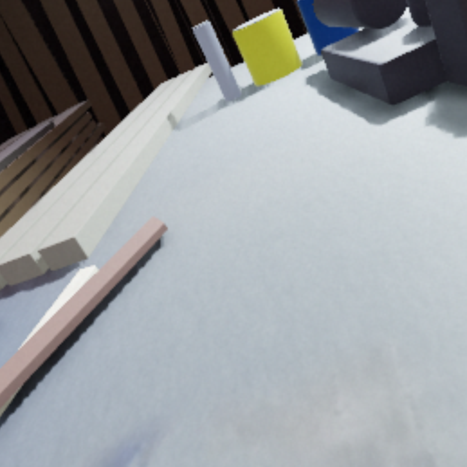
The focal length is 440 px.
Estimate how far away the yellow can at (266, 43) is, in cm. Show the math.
Real span ≈ 11.1 cm
Edges: (256, 21), (281, 77)
Apparent span = √((281 − 256)² + (77 − 21)²) = 61 px
Depth = focal length × real span ÷ apparent span = 440 × 11.1 ÷ 61 = 80.1 cm
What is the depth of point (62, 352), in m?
0.335
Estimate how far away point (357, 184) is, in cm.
36.3
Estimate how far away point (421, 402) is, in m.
0.182
